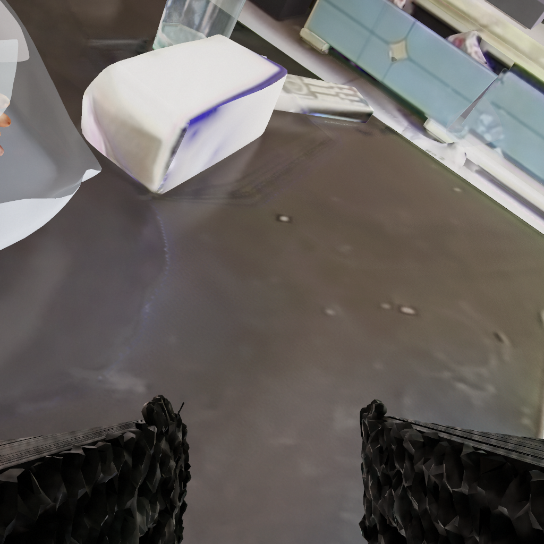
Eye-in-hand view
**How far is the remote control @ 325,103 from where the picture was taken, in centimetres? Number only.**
58.9

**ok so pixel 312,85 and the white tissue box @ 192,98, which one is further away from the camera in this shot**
pixel 312,85

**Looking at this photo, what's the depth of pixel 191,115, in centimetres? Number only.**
36.7

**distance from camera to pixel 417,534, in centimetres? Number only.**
6.5

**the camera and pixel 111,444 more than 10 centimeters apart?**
Nope.

